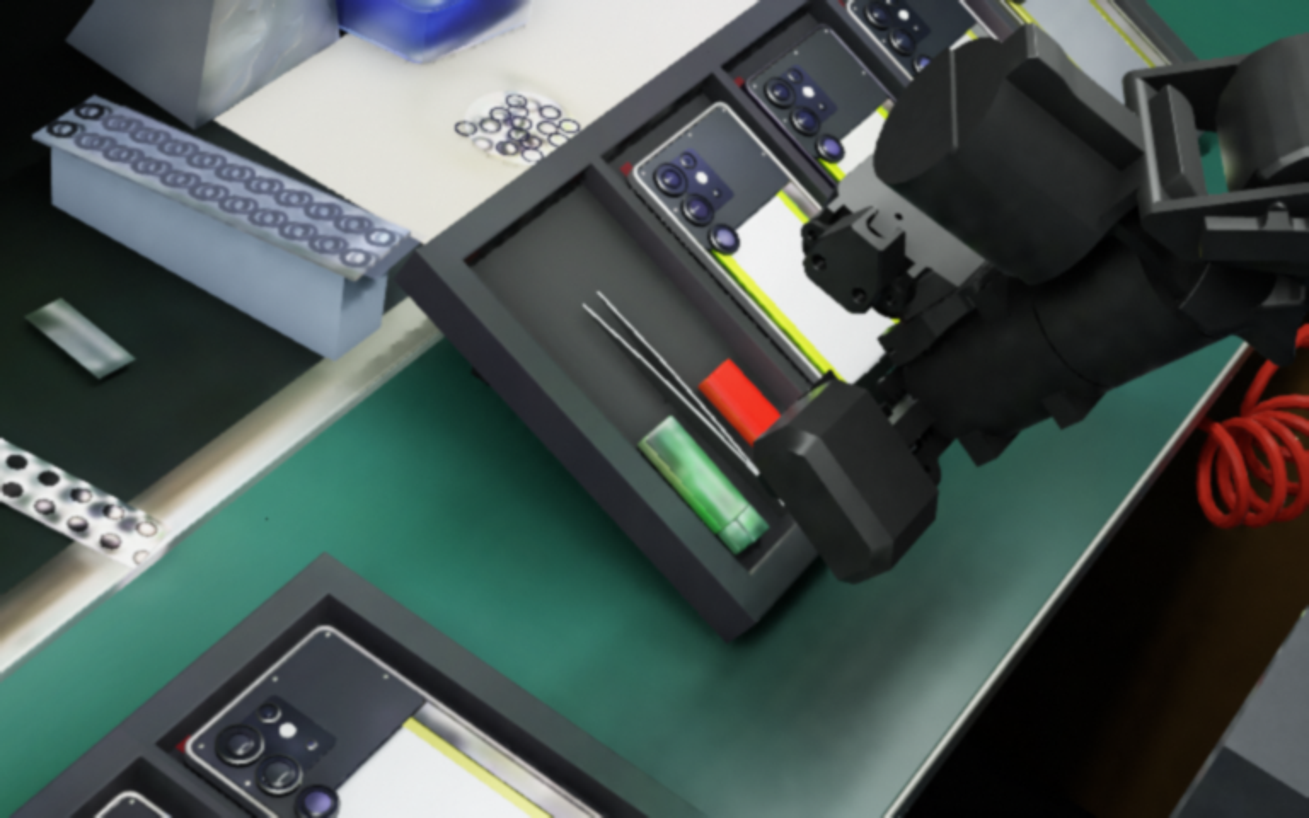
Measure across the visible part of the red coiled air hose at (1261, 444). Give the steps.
Physical size ≈ 5.5 cm
Edges: (1203, 444), (1301, 444)
Apparent size = 1301 − 1203 = 98 px
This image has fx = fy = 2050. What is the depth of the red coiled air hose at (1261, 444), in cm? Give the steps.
Distance from the camera = focal length × physical size ÷ apparent size = 2050 × 5.5 ÷ 98 = 115.1 cm
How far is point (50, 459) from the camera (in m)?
0.857
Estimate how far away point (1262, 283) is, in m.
0.667
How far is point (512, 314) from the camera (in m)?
0.850
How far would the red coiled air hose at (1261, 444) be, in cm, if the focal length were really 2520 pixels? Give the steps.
Distance from the camera = focal length × physical size ÷ apparent size = 2520 × 5.5 ÷ 98 = 141.4 cm
